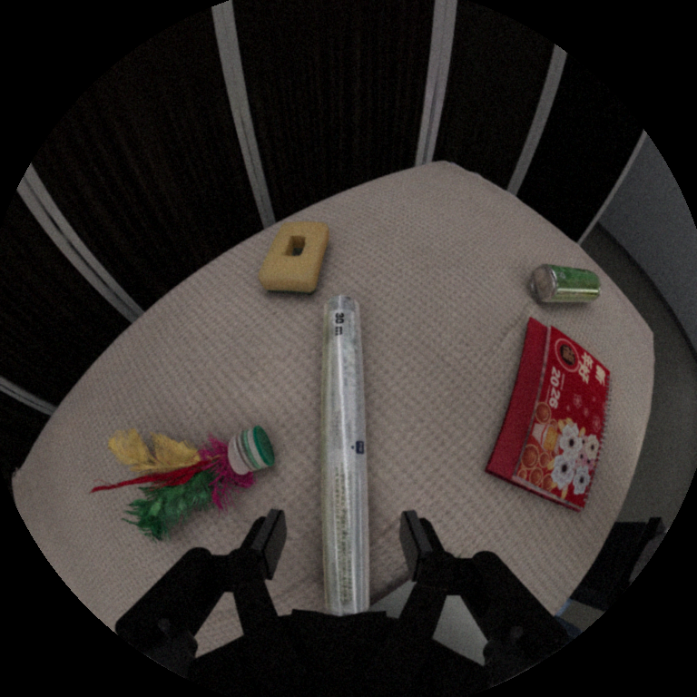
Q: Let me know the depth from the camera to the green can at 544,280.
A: 11.0 in
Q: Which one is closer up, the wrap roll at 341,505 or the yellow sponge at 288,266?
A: The wrap roll
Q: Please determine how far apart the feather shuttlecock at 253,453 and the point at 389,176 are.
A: 21.2 in
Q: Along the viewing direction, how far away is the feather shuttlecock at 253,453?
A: 7.3 in
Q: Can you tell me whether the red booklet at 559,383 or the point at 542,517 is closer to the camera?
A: The point at 542,517
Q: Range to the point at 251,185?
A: 23.2 in
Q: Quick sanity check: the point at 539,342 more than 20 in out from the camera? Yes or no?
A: No
